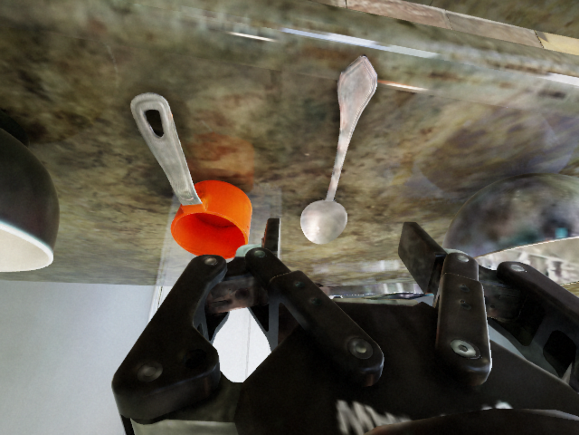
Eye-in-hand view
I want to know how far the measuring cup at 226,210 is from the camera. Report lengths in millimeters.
About 189 millimeters.
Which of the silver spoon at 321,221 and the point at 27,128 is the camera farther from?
The silver spoon at 321,221.
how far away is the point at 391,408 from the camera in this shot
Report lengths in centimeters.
About 6 centimeters.
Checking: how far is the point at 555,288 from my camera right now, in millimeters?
About 102 millimeters.
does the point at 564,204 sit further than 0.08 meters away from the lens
Yes.
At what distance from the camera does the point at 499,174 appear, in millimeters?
About 202 millimeters.
